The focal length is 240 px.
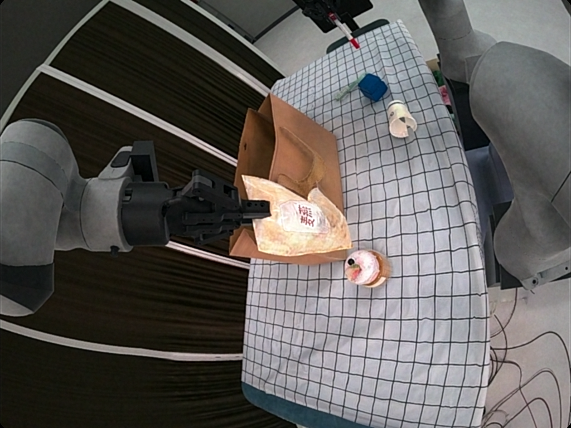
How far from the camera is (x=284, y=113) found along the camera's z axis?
1.939 ft

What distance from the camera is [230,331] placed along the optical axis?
1.079 metres

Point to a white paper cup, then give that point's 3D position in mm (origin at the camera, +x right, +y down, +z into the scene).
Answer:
(397, 109), at (288, -268, 540)

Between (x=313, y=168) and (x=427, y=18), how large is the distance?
477mm

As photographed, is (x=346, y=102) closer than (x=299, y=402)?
No

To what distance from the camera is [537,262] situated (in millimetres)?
215

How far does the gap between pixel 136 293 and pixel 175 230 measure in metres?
0.665

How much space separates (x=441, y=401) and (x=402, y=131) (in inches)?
25.88

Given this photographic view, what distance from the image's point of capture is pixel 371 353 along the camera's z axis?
46.6 cm

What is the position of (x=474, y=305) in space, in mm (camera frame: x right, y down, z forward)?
(370, 178, 353)

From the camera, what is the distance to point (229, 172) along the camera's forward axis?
117.6 cm

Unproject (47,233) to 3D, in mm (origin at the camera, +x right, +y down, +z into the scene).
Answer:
(-194, 16, 131)

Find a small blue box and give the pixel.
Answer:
[377, 87]

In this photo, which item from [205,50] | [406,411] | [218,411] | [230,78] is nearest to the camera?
[406,411]

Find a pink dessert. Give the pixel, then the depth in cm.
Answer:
(367, 263), 44.6 cm

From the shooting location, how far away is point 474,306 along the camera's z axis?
13.85 inches

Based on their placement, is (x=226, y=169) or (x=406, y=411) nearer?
(x=406, y=411)

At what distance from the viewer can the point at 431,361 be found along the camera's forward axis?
14.56 inches

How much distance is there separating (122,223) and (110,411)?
81.8 centimetres

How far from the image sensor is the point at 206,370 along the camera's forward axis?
880 millimetres

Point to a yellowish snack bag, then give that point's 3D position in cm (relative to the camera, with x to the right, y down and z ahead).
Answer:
(276, 232), at (-1.0, 2.2, 28.4)
